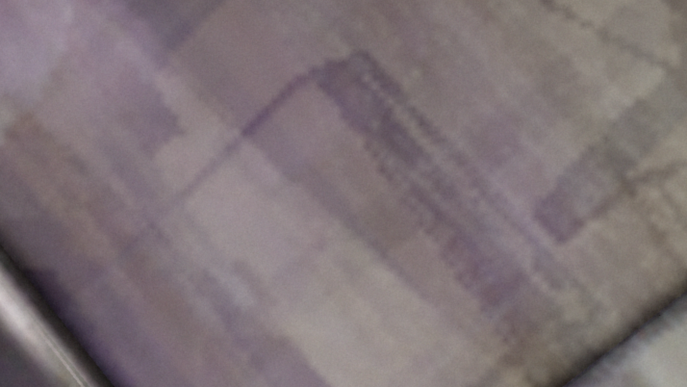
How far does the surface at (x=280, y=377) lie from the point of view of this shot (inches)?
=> 32.9 inches
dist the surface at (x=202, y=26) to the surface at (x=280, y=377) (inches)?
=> 3.2 inches
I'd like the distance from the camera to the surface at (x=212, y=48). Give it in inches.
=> 32.1 inches
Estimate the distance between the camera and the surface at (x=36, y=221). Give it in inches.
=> 33.6 inches
